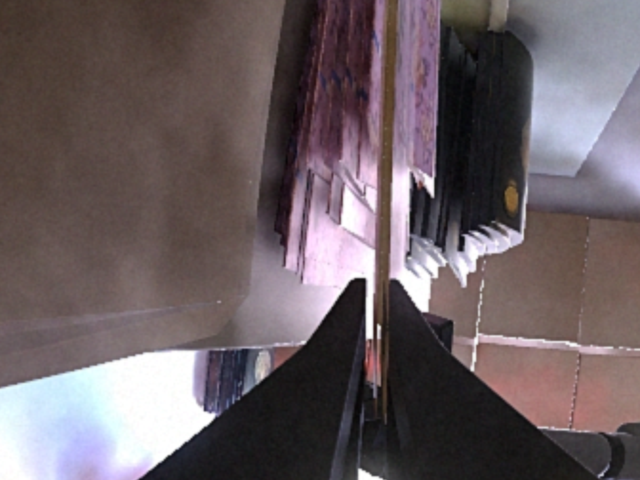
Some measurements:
Which sits further from the lens, the spot at column 242, row 220 or the spot at column 20, row 372?
the spot at column 242, row 220
Distance between the spot at column 20, row 372 and the spot at column 593, row 162 please
(Unit: centimetres)
around 187.1 cm
The spot at column 357, row 433 — depth? (Unit: centimetres)
around 9.9 cm
In three-dimensional space, how far apart are the spot at column 364, row 216 and the spot at column 357, row 433? (Unit: centimetres)
around 51.1 cm
What's the camera depth reading for the spot at column 364, row 216? (Unit: centimetres)
around 60.4 cm
Estimate the camera's range to the spot at column 336, row 90. (Unit: centimetres)
around 45.2 cm
